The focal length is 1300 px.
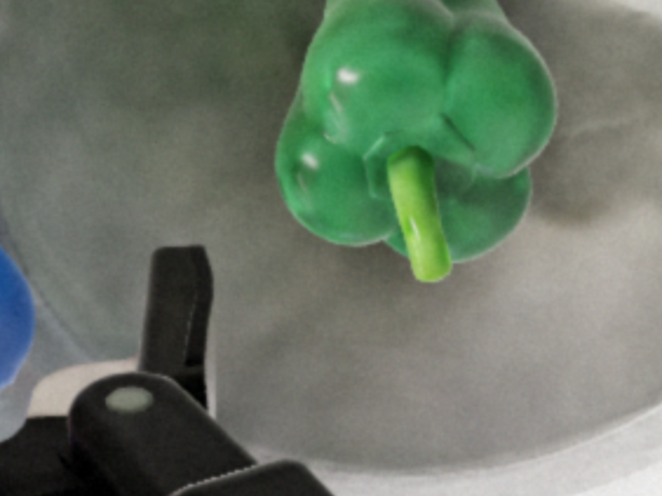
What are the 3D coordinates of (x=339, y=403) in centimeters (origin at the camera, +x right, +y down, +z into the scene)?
(0.2, 3.2, 26.9)

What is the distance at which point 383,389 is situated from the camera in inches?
10.69

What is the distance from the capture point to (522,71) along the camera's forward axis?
8.50 inches

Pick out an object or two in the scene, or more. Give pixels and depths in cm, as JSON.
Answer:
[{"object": "green pepper", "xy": [407, 106], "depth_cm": 21.5}]

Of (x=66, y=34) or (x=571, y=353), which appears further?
(x=571, y=353)

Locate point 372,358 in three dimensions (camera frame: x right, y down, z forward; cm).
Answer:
(0.9, 2.3, 27.5)

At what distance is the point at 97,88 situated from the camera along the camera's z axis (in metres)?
0.250

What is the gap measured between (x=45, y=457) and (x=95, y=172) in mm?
137

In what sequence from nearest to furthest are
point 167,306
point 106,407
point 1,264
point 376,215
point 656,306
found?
point 106,407, point 167,306, point 1,264, point 376,215, point 656,306

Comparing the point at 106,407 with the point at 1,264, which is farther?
the point at 1,264

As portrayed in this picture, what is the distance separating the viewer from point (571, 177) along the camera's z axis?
27.2 cm

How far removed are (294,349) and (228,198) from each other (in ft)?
0.114

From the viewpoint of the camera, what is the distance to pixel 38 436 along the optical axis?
126 mm

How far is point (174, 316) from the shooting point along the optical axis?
0.144 meters

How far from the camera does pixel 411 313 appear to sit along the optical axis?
0.279 meters

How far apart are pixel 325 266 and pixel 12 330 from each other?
0.311ft

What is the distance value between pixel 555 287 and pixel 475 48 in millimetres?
73

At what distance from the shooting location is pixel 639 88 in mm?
260
